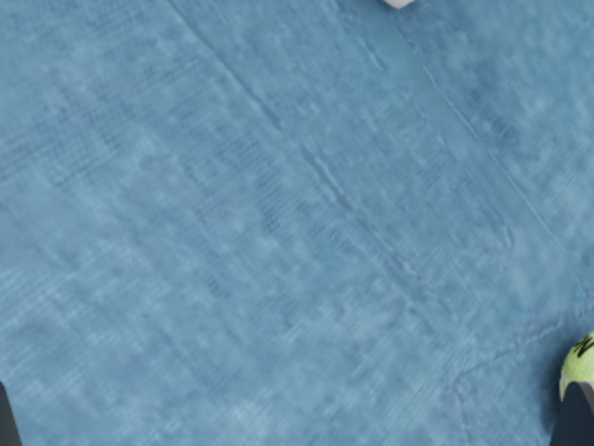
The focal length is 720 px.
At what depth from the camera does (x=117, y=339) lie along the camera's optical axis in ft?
0.773

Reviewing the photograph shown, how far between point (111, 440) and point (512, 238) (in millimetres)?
221

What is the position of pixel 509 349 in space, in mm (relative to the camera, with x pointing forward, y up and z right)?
(348, -61, 102)

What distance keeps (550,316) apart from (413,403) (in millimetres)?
106

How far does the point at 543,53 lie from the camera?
40.1 cm

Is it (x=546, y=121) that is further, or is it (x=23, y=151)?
(x=546, y=121)

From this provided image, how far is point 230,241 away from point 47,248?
0.067m

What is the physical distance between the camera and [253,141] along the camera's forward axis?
0.913 ft

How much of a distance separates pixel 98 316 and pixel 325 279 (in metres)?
0.095

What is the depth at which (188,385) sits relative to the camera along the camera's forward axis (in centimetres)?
24.8

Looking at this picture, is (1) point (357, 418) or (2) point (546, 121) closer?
(1) point (357, 418)

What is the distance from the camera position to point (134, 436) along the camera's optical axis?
0.234 meters

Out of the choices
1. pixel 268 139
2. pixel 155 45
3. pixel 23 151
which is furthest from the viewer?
pixel 268 139

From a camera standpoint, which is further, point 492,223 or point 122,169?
point 492,223

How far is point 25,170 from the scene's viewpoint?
226 mm

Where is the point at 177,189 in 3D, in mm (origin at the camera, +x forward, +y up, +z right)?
(256, 12, -42)

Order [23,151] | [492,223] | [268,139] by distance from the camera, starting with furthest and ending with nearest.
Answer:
[492,223], [268,139], [23,151]

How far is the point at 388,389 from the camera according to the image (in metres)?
0.301

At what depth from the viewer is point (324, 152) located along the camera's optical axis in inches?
11.74

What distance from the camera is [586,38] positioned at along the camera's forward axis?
16.87 inches

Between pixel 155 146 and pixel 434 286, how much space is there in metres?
0.143

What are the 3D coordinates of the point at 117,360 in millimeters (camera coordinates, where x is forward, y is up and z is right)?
(235, -45, -58)

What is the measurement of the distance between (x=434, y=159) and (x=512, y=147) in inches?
2.32
